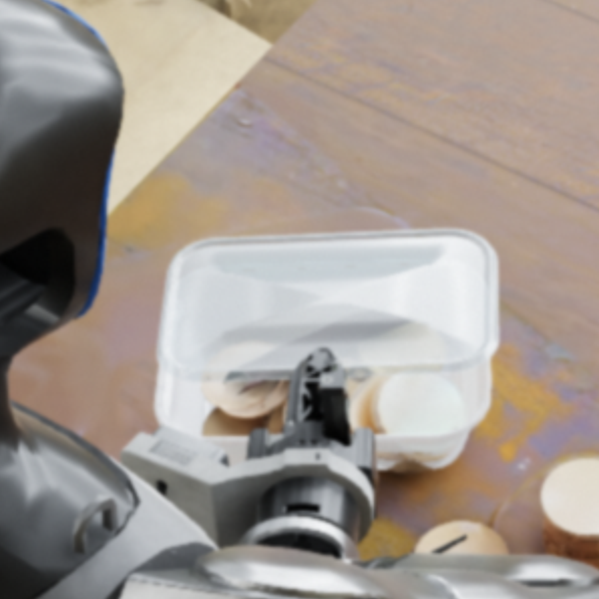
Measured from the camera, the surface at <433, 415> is 1.5 m away.
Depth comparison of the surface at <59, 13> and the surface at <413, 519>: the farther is the surface at <413, 519>.
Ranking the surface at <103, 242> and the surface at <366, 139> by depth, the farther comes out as the surface at <366, 139>.
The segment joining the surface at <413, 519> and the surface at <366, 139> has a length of 0.3 m.
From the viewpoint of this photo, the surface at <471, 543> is 1.4 m away.
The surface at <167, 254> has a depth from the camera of 1.6 m.
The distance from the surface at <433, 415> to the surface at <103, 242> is 0.5 m.
